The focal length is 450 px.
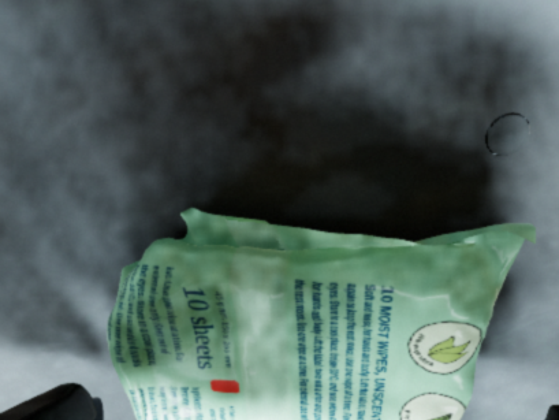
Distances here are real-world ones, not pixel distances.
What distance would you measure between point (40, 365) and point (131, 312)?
4.6 cm

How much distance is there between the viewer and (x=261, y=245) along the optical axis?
0.269 feet

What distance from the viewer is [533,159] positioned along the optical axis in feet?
0.263

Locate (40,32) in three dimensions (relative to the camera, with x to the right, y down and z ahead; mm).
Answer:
(-37, -27, 77)

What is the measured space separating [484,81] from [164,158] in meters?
0.058

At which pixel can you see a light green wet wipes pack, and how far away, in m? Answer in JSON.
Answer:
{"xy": [263, 331], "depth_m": 0.080}

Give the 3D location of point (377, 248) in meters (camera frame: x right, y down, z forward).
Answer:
(0.017, 0.007, 0.075)

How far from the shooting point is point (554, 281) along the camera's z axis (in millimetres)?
93

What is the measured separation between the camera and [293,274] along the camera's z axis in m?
0.077

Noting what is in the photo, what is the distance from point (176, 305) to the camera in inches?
3.22

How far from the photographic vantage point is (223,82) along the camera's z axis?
0.257 feet

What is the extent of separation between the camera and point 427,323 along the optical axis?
7.3 cm

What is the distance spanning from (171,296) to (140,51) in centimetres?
4.1

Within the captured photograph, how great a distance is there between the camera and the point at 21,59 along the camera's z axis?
0.260ft
